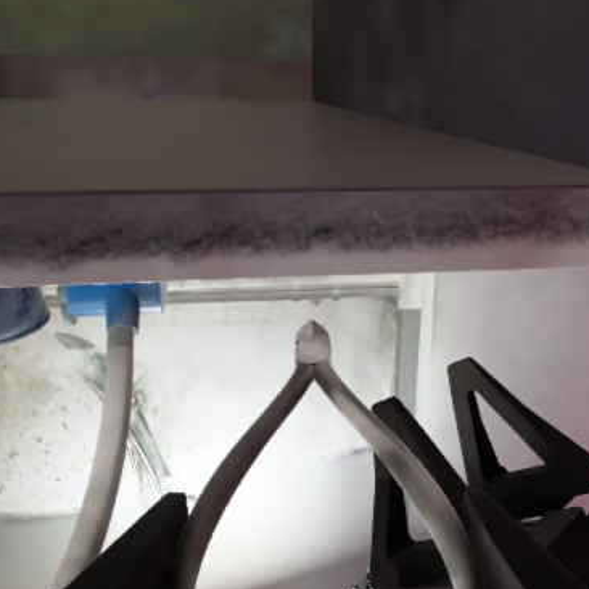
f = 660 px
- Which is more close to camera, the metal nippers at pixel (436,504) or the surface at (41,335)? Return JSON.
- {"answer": "metal nippers at pixel (436,504)"}
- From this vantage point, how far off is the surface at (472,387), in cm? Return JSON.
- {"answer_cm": 30.4}
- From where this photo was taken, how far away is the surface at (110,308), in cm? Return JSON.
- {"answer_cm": 22.8}
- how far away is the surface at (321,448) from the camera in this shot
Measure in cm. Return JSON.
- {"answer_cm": 48.6}
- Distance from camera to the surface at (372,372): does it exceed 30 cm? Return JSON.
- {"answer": true}
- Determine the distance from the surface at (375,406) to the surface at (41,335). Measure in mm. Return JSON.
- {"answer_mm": 257}
